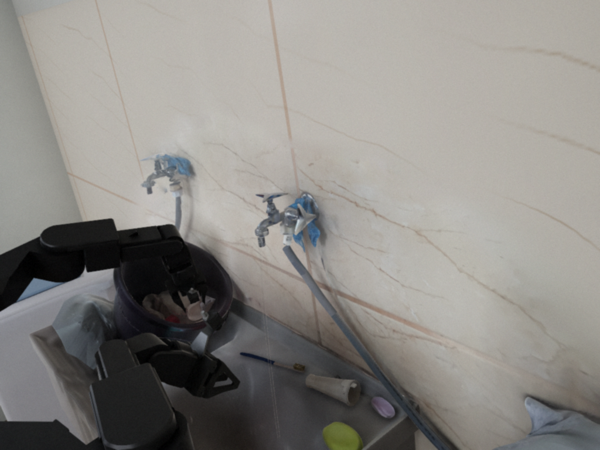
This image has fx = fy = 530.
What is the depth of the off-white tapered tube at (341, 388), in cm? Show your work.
True size: about 12.0 cm
Edges: (311, 374), (359, 396)
Size in pixels = sqrt((359 - 311)^2 + (396 - 374)^2) = 53 px
Depth = focal length * true size / size in pixels = 530 * 12.0 / 53 = 120.0 cm
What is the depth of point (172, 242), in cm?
132.7
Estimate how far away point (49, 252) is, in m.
1.194
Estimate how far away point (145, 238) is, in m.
1.308
